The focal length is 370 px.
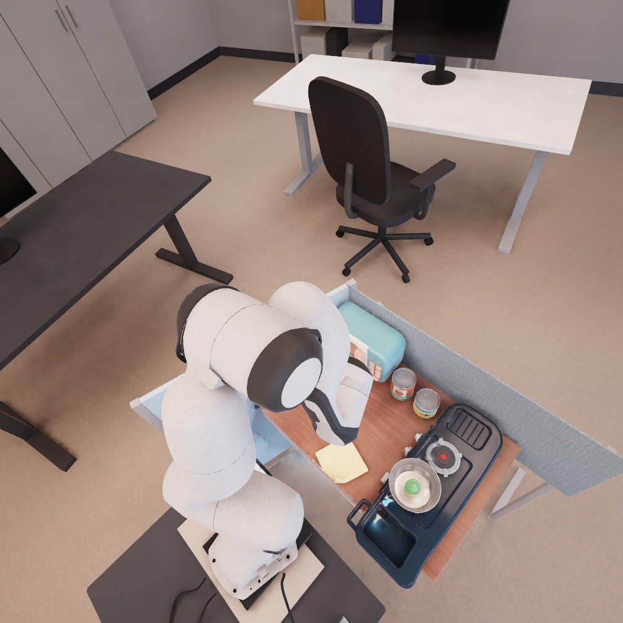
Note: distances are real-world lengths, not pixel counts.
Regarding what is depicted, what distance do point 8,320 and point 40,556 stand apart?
1.02m

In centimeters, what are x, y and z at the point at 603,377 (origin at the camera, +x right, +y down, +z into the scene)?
(140.6, 31.5, 178.8)

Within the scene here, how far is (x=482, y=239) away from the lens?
95.20 inches

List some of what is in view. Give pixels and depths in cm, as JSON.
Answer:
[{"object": "yellow folded cloth", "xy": [345, 458], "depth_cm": 99.2}, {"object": "silver metal pot", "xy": [405, 469], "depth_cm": 91.7}, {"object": "black toy stove", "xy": [413, 537], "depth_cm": 84.0}]

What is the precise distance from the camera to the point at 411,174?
2124mm

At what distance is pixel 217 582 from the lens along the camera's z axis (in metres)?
0.86

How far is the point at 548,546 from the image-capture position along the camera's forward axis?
1417 mm

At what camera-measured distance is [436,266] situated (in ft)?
7.62

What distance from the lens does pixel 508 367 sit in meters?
1.87

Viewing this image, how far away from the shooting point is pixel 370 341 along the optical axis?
1.03 meters

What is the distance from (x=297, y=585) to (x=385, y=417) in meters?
0.45

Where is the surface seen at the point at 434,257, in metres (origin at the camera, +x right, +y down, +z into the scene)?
(0.784, -0.344, 2.369)

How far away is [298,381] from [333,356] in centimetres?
17.1

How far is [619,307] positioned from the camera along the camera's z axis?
6.589 ft

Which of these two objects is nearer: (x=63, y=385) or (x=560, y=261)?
(x=63, y=385)

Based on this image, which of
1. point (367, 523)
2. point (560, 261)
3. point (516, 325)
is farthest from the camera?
point (560, 261)

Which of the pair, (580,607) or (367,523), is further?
(580,607)

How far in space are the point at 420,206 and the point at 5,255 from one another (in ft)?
6.54
